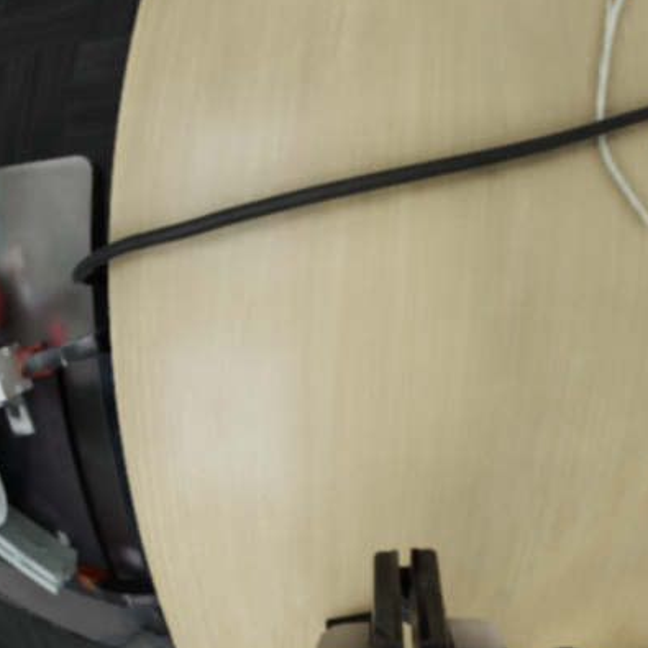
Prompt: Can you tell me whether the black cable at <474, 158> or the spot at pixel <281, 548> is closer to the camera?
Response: black cable at <474, 158>

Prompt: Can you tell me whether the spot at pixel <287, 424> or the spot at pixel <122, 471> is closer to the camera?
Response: spot at pixel <287, 424>

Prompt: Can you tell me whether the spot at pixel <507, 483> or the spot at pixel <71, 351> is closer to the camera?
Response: spot at pixel <507, 483>

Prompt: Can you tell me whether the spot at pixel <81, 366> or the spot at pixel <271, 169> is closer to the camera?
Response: spot at pixel <271, 169>

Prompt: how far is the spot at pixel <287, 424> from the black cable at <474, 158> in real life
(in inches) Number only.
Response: 6

